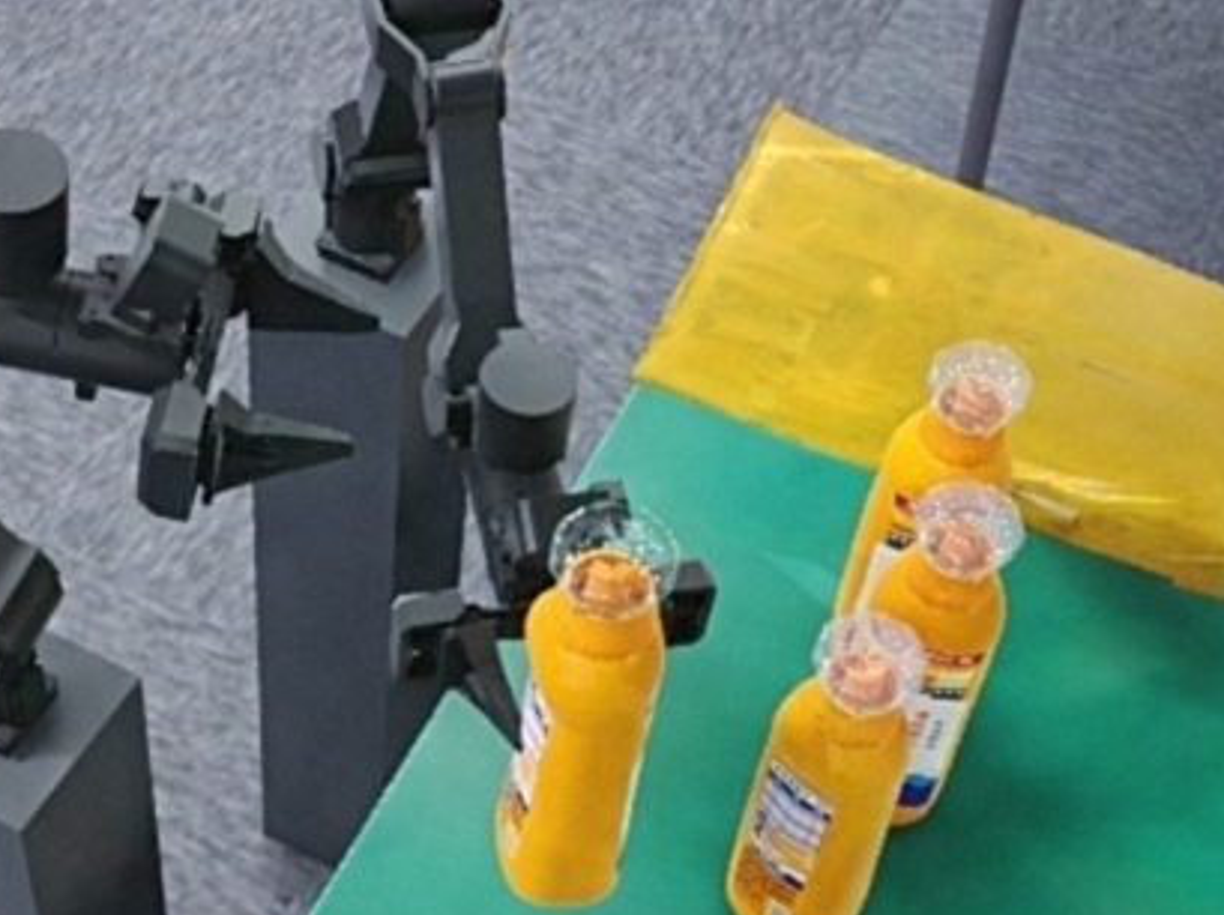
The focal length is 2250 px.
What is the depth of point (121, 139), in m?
3.025
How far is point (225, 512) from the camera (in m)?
2.660
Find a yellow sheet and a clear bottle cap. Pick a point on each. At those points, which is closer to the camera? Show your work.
Yellow sheet: at (1147, 435), depth ~ 179.8 cm
Clear bottle cap: at (977, 369), depth ~ 142.3 cm
Comparison: 142.3 < 179.8
Closer to the camera: clear bottle cap
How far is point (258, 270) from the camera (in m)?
1.170
